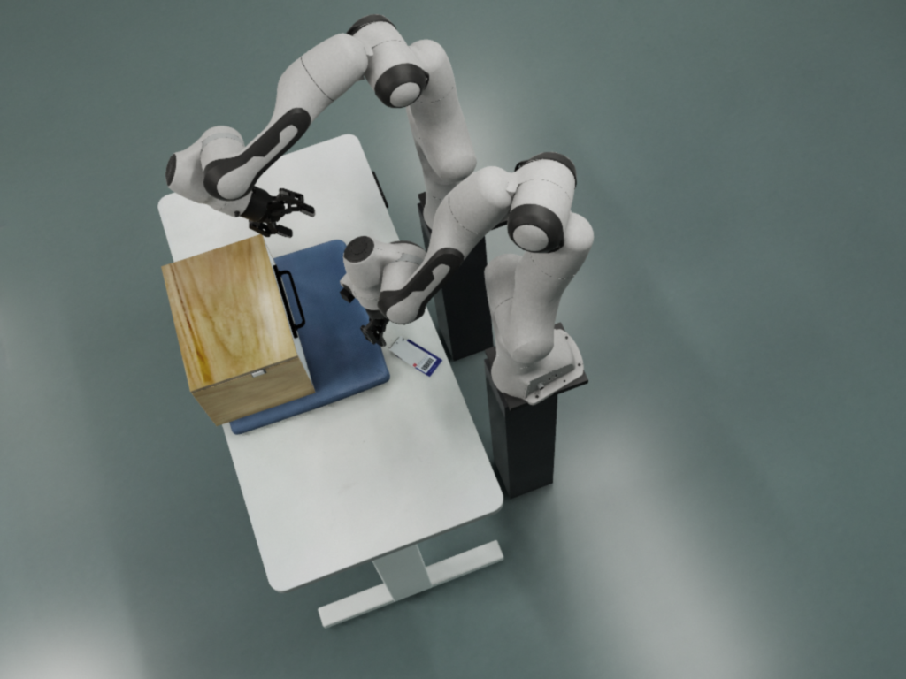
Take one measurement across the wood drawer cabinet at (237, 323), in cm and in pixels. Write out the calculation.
True size ≈ 40.1 cm
Edges: (213, 249), (265, 409)
Size in pixels = √((265 - 213)² + (409 - 249)²) = 168 px
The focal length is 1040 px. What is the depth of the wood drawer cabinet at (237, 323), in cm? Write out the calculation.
Distance from the camera = focal length · true size / size in pixels = 1040 · 40.1 / 168 = 248.2 cm
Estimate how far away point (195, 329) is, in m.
2.390
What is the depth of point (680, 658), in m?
2.933
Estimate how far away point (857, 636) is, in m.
2.927
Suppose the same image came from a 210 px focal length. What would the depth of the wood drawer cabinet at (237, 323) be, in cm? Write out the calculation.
Distance from the camera = focal length · true size / size in pixels = 210 · 40.1 / 168 = 50.1 cm
